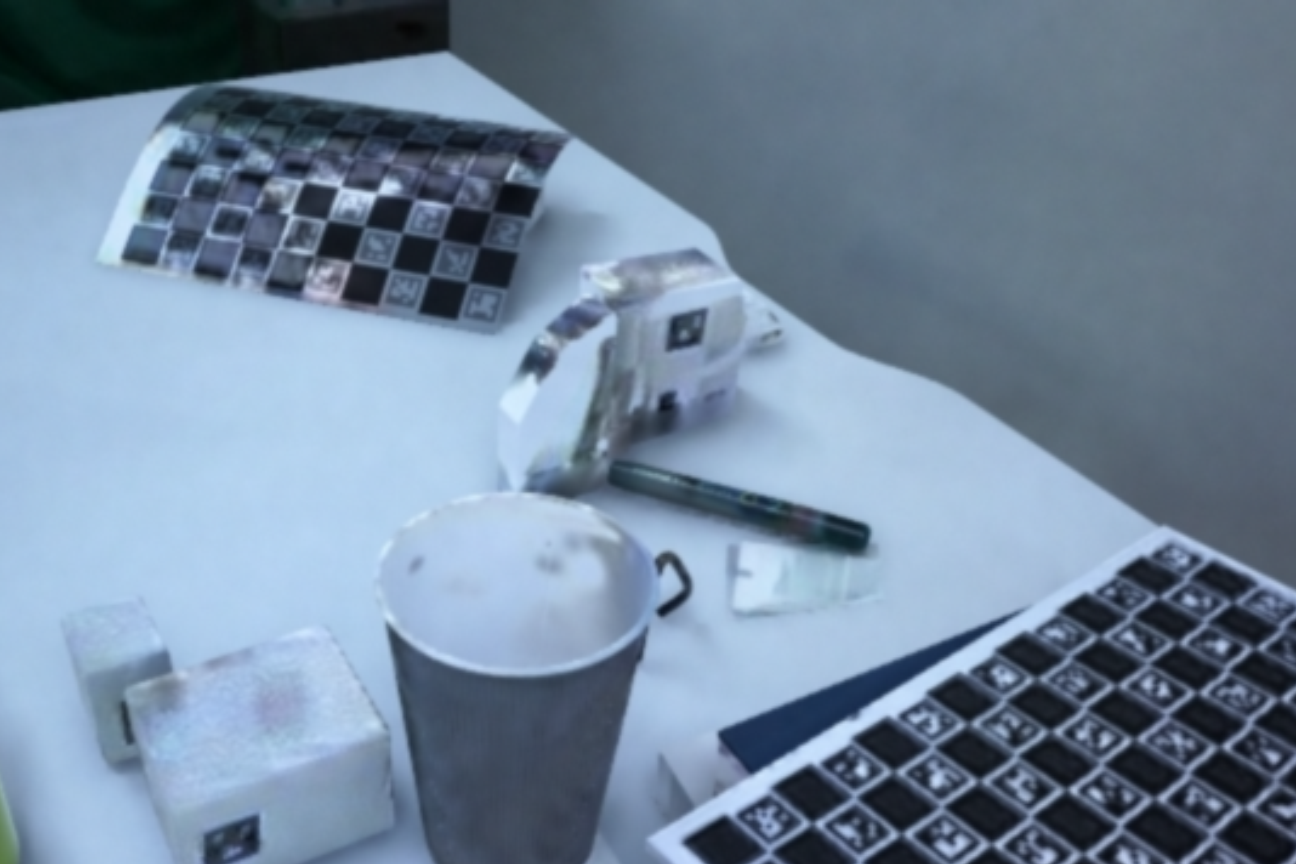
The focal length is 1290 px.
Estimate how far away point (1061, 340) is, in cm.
120.1
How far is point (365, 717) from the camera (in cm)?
49.3
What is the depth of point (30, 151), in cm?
107.0
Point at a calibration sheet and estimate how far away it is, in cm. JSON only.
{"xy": [202, 171], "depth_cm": 92.4}
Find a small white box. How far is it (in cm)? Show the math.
Pixel: (290, 707)
Endpoints: (150, 800), (378, 713)
Size in the image = sqrt((378 - 150)^2 + (800 - 713)^2) = 244 px
True size: about 9.3 cm
Depth = focal length * true size / size in the image = 1290 * 9.3 / 244 = 49.2 cm
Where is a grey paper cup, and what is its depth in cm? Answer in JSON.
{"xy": [537, 649], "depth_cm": 51.3}
